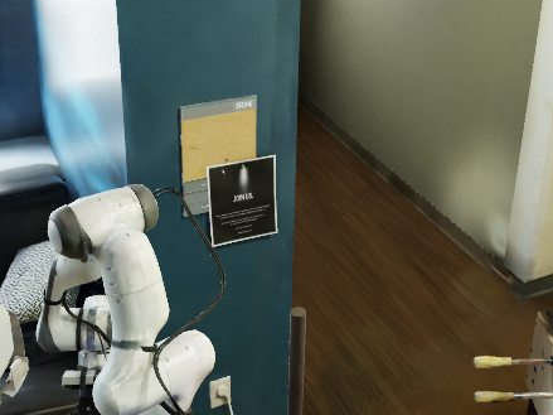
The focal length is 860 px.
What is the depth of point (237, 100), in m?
2.509
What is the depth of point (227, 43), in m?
2.441
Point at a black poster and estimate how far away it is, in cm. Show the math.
Position in the image: (232, 194)
Edge pixels: (209, 203), (275, 198)
Size in the image = √((275 - 209)² + (203 - 198)²) = 66 px
Physical size ≈ 21.3 cm
Depth = focal length · physical size / size in the image = 860 · 21.3 / 66 = 277.5 cm
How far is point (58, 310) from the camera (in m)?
1.917
